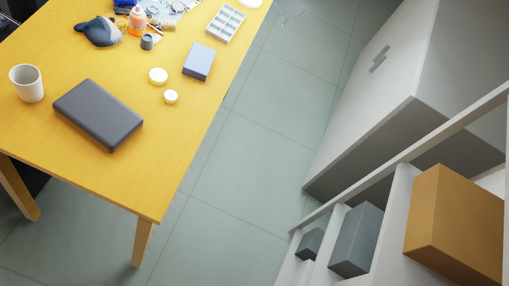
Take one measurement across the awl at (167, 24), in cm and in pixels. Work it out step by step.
Real span ≈ 7.9 cm
Edges: (152, 24), (176, 24)
Apparent span = 176 - 152 = 24 px
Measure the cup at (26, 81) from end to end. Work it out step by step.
Real span ≈ 10.0 cm
Edges: (21, 64), (33, 102)
Apparent span = √((33 - 21)² + (102 - 64)²) = 40 px
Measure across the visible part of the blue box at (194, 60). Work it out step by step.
Real span ≈ 7.9 cm
Edges: (186, 57), (210, 66)
Apparent span = √((210 - 186)² + (66 - 57)²) = 26 px
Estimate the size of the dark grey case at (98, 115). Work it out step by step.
Real span ≈ 20.1 cm
Edges: (67, 92), (129, 138)
Apparent span = √((129 - 67)² + (138 - 92)²) = 77 px
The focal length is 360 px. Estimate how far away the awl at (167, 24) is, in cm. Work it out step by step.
Distance from the camera = focal length · real span / apparent span = 360 · 7.9 / 24 = 118.5 cm
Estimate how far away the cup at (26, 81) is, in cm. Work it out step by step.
Distance from the camera = focal length · real span / apparent span = 360 · 10.0 / 40 = 90.0 cm
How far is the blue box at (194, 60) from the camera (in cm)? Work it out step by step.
Distance from the camera = focal length · real span / apparent span = 360 · 7.9 / 26 = 109.4 cm
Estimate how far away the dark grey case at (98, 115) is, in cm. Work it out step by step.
Distance from the camera = focal length · real span / apparent span = 360 · 20.1 / 77 = 94.0 cm
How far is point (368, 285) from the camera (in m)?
0.967
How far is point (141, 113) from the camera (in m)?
1.035
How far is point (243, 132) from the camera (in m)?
2.209
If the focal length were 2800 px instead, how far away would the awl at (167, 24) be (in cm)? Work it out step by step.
Distance from the camera = focal length · real span / apparent span = 2800 · 7.9 / 24 = 921.7 cm
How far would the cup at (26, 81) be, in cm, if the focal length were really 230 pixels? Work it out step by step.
Distance from the camera = focal length · real span / apparent span = 230 · 10.0 / 40 = 57.5 cm
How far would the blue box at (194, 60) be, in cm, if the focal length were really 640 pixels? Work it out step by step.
Distance from the camera = focal length · real span / apparent span = 640 · 7.9 / 26 = 194.5 cm
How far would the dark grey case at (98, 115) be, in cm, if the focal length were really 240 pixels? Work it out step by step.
Distance from the camera = focal length · real span / apparent span = 240 · 20.1 / 77 = 62.6 cm
